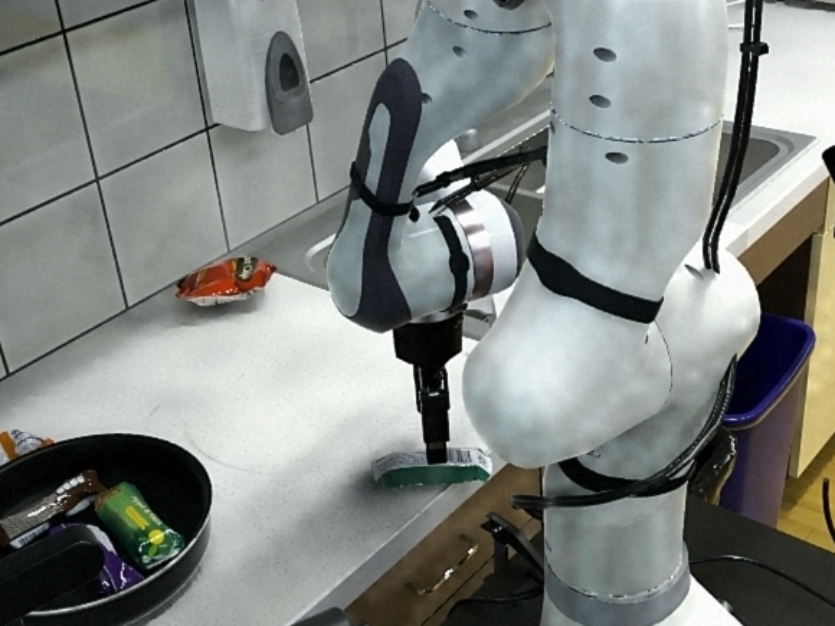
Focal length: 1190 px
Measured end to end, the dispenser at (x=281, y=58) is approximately 0.14 m.
